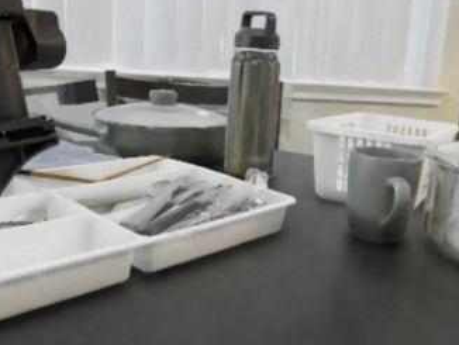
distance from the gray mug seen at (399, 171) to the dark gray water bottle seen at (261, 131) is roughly 32.4 centimetres
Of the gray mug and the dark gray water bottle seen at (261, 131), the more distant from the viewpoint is the dark gray water bottle.
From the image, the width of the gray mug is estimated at 8.1 centimetres.
